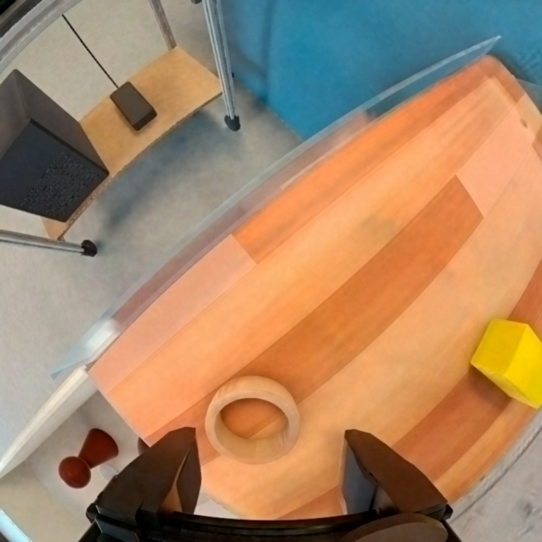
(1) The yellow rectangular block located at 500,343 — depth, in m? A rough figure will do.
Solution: Close to 0.10 meters.
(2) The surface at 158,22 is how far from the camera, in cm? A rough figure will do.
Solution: I'd estimate 40 centimeters.
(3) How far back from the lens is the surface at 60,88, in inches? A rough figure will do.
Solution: Maybe 26 inches.
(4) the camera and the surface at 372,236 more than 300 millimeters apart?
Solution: nope
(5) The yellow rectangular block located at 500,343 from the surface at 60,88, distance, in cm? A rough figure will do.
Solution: The distance is about 136 centimeters.
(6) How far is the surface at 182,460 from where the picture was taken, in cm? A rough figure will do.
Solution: Around 6 centimeters.
